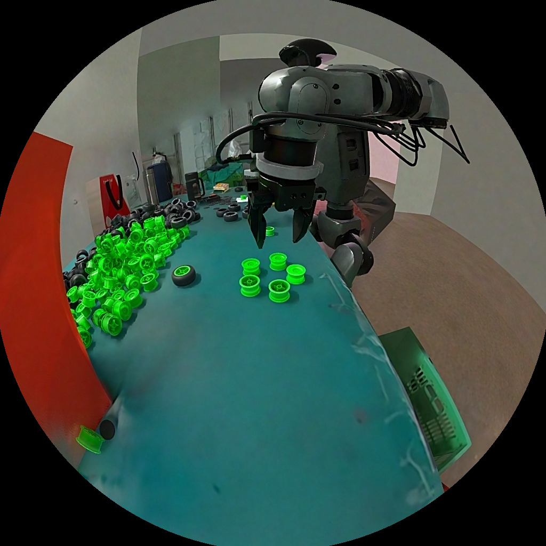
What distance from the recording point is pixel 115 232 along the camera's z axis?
451 millimetres

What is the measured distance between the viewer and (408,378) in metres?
0.539

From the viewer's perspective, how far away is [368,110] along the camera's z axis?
0.374ft

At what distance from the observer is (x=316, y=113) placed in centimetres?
10.9

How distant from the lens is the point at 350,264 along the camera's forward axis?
0.489 metres

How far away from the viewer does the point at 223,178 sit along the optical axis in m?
1.967

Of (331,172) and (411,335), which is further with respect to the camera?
(411,335)

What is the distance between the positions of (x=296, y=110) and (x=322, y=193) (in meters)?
0.093

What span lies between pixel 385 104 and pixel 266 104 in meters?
0.112

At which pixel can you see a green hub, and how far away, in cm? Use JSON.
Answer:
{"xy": [281, 296], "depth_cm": 29.7}

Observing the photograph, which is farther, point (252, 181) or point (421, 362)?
point (421, 362)

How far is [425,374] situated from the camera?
1.500 feet

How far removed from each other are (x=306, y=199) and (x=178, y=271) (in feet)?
0.948

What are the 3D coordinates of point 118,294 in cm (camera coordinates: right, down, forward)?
(-30.1, 4.1, 28.8)

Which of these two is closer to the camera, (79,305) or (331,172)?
(79,305)

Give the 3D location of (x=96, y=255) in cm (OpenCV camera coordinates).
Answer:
(-41.4, -4.2, 31.6)

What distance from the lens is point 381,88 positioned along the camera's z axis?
3.97 inches

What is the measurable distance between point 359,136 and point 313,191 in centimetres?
35.1
